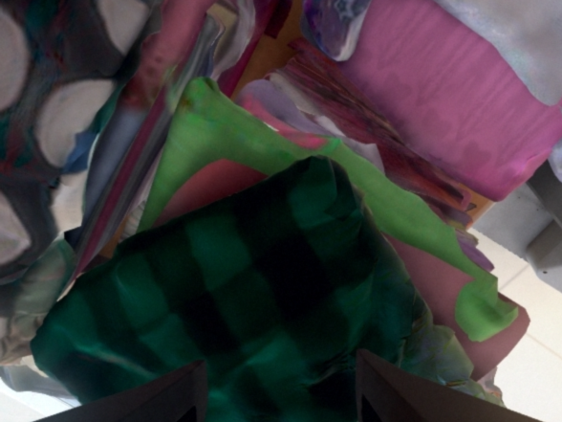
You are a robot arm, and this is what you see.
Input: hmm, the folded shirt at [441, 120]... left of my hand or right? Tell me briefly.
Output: Hmm, right.
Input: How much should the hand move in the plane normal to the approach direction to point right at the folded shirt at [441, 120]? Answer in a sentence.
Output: Move the gripper 8.4 cm right and 6.9 cm up.
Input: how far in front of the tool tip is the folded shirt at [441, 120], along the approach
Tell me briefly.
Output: Around 14.3 cm forward.
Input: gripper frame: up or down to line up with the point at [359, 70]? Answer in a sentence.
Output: In the tool frame, the vertical direction toward the point at [359, 70] is up.
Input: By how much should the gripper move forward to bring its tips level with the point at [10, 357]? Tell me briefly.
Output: 10.4 cm along the approach axis.
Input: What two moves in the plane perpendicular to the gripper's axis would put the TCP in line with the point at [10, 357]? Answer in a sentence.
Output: In the gripper's frame, pointing the fingers straight at the point at [10, 357] calls for a shift of 15.5 cm left and 5.7 cm down.
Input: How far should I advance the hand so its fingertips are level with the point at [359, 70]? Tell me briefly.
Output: 15.8 cm or so.
